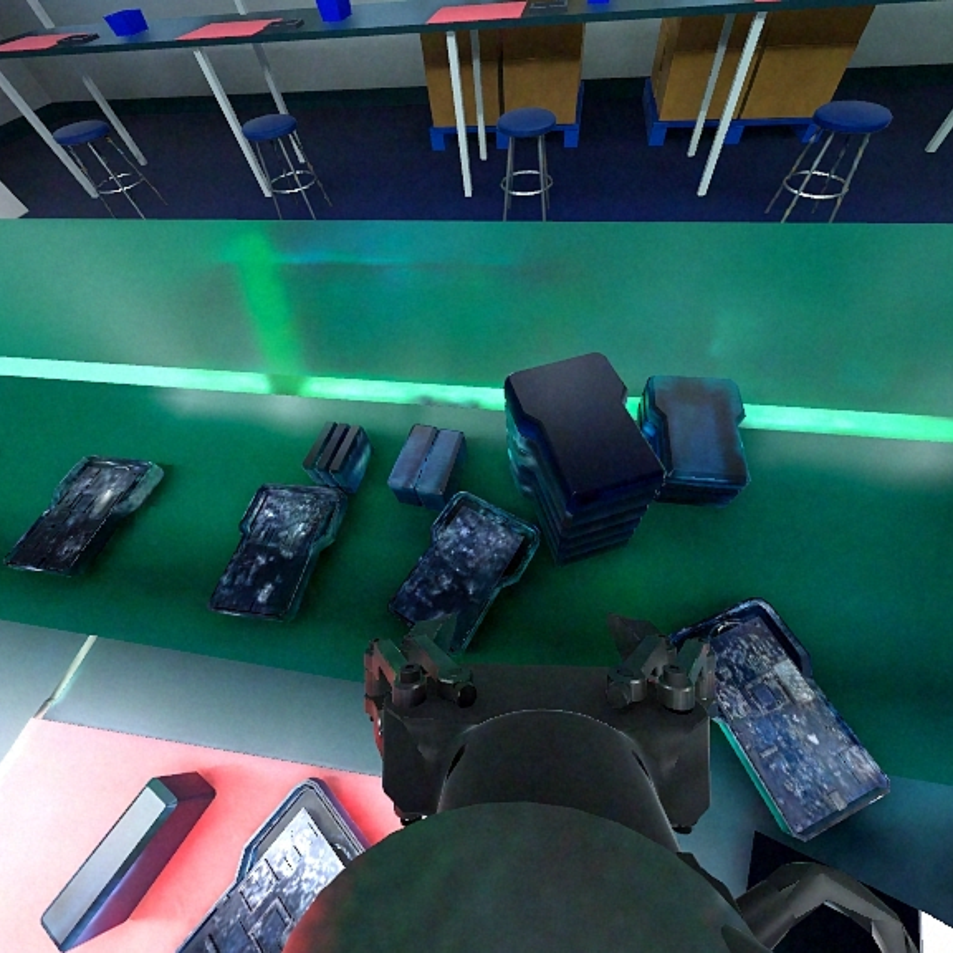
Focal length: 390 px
**Question:** From this photo, how wide is the shell located at (604, 434) in inches? Format: JSON
**Answer:** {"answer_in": 3.1}

**Question:** I need the actual distance from the battery pack located at (416, 459) to the shell located at (604, 434), not the on-screen one. (in inches) Format: JSON
**Answer:** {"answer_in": 8.3}

